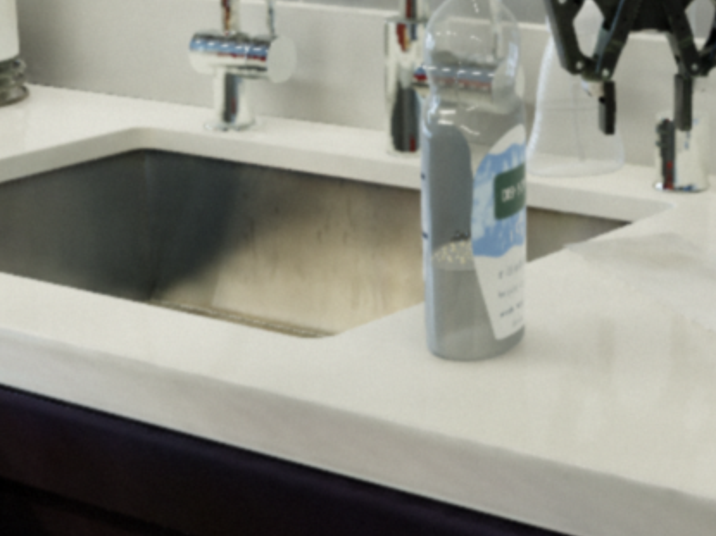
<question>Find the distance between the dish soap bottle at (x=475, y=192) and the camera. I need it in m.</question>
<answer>1.16 metres</answer>
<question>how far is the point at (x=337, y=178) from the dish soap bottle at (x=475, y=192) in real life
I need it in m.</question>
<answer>0.60 metres</answer>
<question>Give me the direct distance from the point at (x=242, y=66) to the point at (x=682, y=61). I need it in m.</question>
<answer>0.50 metres</answer>
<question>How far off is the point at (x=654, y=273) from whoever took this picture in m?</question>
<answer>1.36 metres</answer>
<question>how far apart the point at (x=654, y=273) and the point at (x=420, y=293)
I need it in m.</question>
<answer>0.40 metres</answer>
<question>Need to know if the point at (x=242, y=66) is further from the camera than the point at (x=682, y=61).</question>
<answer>yes</answer>
